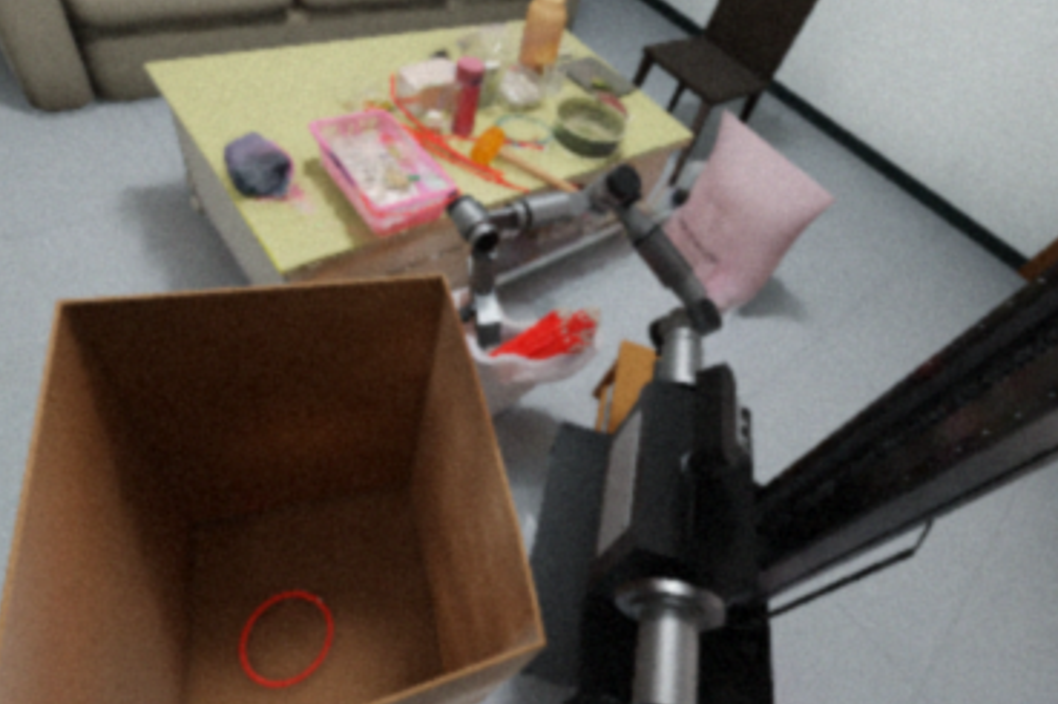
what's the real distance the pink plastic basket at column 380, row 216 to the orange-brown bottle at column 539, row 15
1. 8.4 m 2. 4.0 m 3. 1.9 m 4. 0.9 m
4. 0.9 m
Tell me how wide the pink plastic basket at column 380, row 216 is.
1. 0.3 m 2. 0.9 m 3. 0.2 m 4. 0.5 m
3. 0.2 m
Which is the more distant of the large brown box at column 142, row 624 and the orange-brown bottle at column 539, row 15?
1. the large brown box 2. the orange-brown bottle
2. the orange-brown bottle
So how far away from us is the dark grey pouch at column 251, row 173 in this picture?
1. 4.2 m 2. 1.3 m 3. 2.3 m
2. 1.3 m
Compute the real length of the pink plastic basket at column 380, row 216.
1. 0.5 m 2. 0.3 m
2. 0.3 m
